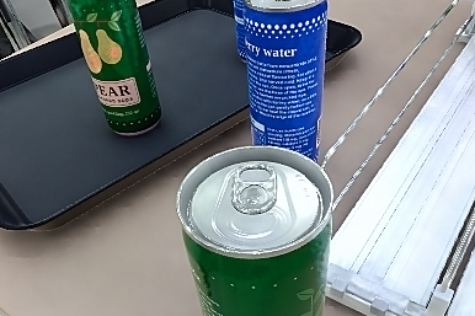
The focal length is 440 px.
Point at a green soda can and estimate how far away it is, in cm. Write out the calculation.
Location: (251, 203)
Edges: (193, 281), (327, 281)
Apparent span = 327 - 193 = 134 px
Real span: about 4.7 cm
Depth = focal length * real span / apparent span = 440 * 4.7 / 134 = 15.4 cm
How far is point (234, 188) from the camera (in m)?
0.15
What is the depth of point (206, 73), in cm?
47.6
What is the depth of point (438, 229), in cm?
28.0
